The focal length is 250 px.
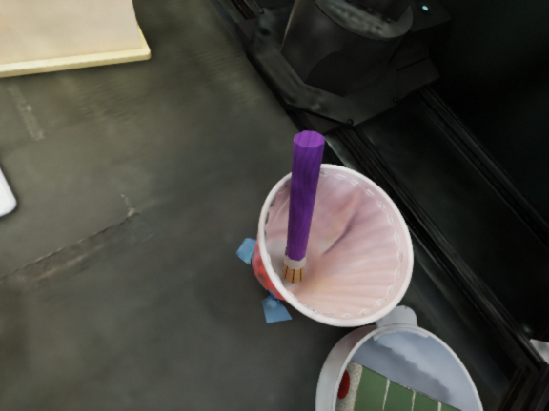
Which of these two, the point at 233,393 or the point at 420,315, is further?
the point at 420,315

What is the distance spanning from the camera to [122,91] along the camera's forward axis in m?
0.262

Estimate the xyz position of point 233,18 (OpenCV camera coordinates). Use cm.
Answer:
(-5.9, -26.5, 35.2)

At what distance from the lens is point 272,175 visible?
28.0cm

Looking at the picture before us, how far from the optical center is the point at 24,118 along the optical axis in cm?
22.3

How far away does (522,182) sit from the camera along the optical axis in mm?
363

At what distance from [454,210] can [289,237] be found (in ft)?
0.892

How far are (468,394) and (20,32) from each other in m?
0.483

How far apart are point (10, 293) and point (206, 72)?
0.286 metres

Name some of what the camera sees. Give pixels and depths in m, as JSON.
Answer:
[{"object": "brush", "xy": [302, 161], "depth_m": 0.134}]

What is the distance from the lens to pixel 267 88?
32.1 cm

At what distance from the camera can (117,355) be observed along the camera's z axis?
186 mm

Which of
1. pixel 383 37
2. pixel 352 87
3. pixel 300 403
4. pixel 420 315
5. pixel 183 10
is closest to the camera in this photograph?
pixel 300 403

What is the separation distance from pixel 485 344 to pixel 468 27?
40.1 centimetres

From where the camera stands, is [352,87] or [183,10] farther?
[183,10]

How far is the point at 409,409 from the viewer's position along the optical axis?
0.598ft

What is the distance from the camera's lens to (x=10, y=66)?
8.94 inches

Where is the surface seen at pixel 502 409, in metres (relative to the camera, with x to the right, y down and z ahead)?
(0.222, 0.200, 0.258)
